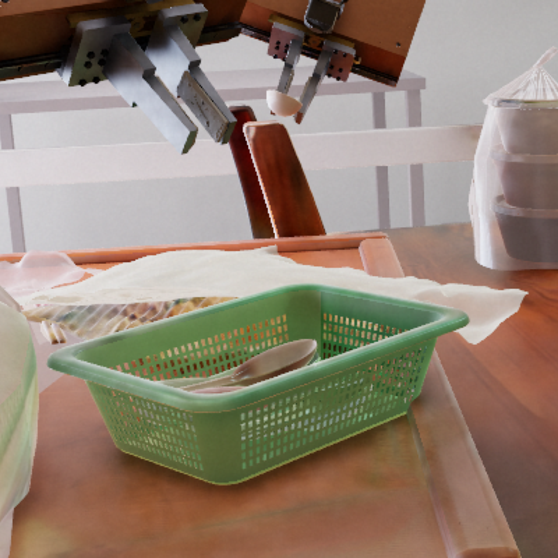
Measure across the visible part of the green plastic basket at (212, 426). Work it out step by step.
Actual span: about 20.1 cm
Opposite edges: (107, 427), (464, 326)
Span in pixels = sqrt((464 - 107)^2 + (427 - 326)^2) = 371 px
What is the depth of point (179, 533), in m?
0.591
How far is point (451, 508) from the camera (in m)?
0.582
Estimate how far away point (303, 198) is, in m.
1.209
